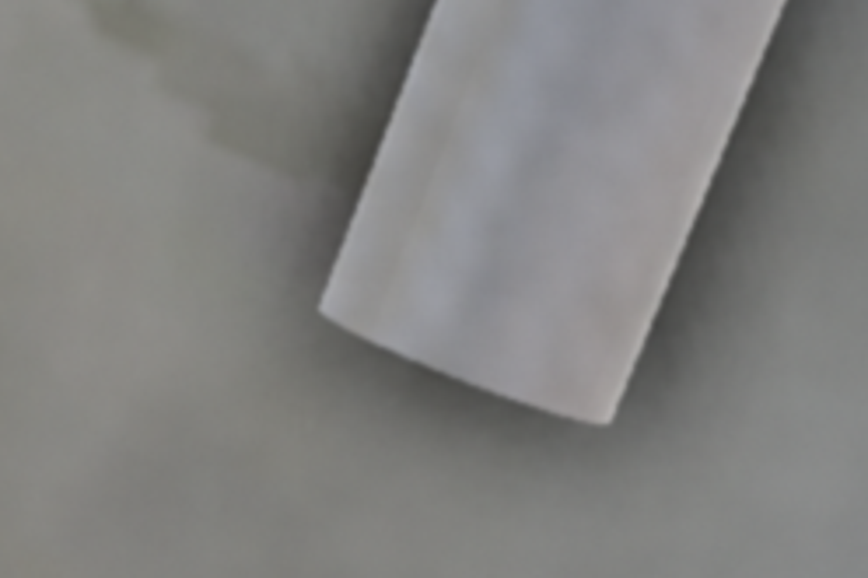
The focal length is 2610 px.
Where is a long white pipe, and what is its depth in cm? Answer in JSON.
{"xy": [561, 208], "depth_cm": 14.8}
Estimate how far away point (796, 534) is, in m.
0.17
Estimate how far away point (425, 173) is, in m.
0.15
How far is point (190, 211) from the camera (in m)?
0.17
